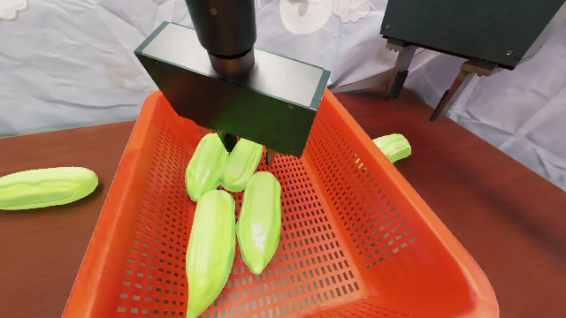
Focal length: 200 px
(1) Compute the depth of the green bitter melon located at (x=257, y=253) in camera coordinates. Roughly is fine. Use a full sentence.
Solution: From where the picture was taken, the green bitter melon located at (x=257, y=253) is about 20cm away.
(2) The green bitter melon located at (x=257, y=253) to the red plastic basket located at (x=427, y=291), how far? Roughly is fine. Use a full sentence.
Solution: Between the green bitter melon located at (x=257, y=253) and the red plastic basket located at (x=427, y=291), the distance is 15cm.
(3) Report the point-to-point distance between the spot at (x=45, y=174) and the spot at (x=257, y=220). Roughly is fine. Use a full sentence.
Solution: distance from the spot at (x=45, y=174) to the spot at (x=257, y=220) is roughly 28cm
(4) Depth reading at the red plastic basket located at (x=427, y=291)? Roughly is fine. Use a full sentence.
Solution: The range from the camera to the red plastic basket located at (x=427, y=291) is 16cm.
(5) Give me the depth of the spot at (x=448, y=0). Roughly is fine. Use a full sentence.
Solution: The distance from the camera to the spot at (x=448, y=0) is 20cm.
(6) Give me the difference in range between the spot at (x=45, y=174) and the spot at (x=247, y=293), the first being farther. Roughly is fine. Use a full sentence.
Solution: Relative to the spot at (x=247, y=293), the spot at (x=45, y=174) is further back by 4cm.
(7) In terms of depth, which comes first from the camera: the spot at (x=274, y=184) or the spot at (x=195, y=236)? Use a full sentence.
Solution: Comparing how far the spot at (x=274, y=184) and the spot at (x=195, y=236) are from the camera, the nearer is the spot at (x=195, y=236).
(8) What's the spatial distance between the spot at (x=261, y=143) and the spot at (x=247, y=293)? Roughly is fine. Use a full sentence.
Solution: The distance separating the spot at (x=261, y=143) and the spot at (x=247, y=293) is roughly 16cm.
